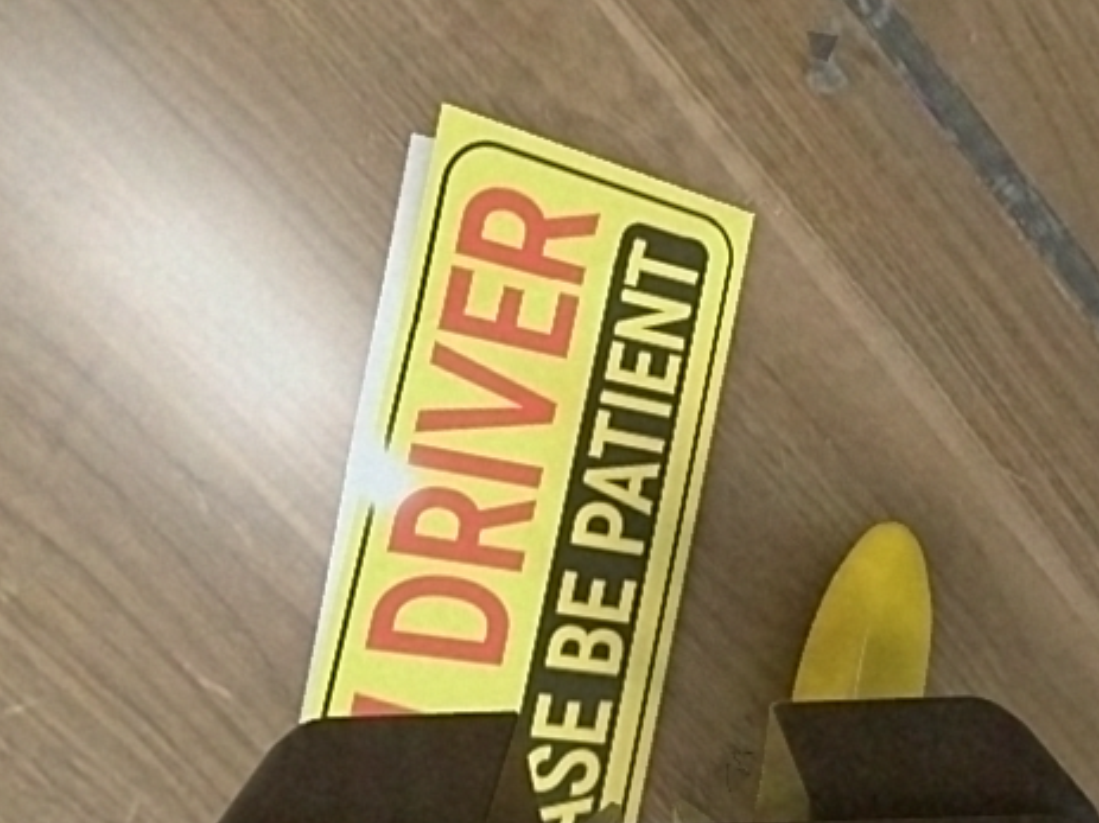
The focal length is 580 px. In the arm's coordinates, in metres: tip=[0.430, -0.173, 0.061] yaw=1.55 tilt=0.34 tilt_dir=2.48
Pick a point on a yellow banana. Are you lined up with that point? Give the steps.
Yellow banana: at (862, 596)
Going straight down, the gripper lands at: (615, 726)
Gap right in the image ≈ 0.073 m
Gap up in the image ≈ 0.039 m
Image right, in the arm's axes = (cos(yaw), sin(yaw)) = (cos(1.55), sin(1.55)) = (0.021, 1.000)
Image up, in the arm's axes = (-sin(yaw), cos(yaw)) = (-1.000, 0.021)
Move = gap right × image right + gap up × image up = 0.073 × (0.021, 1.000) + 0.039 × (-1.000, 0.021) = (-0.037, 0.074) m
Target = tip + move = (0.430, -0.173) + (-0.037, 0.074) = (0.393, -0.099) m
Length of the move = √((-0.037)² + 0.074²) = 0.083 m
Lined up (within 0.02 m)? 0.083 ≥ 0.02, so no
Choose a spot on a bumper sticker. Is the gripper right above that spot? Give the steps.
Bumper sticker: at (606, 392)
Going straight down, the gripper lands at: (615, 726)
Gap right in the image ≈ 0.002 m
Gap up in the image ≈ 0.102 m
Image right, in the arm's axes = (cos(yaw), sin(yaw)) = (cos(1.55), sin(1.55)) = (0.021, 1.000)
Image up, in the arm's axes = (-sin(yaw), cos(yaw)) = (-1.000, 0.021)
Move = gap right × image right + gap up × image up = 0.002 × (0.021, 1.000) + 0.102 × (-1.000, 0.021) = (-0.102, 0.004) m
Target = tip + move = (0.430, -0.173) + (-0.102, 0.004) = (0.328, -0.169) m
Length of the move = √((-0.102)² + 0.004²) = 0.102 m
Lined up (within 0.02 m)? 0.102 ≥ 0.02, so no
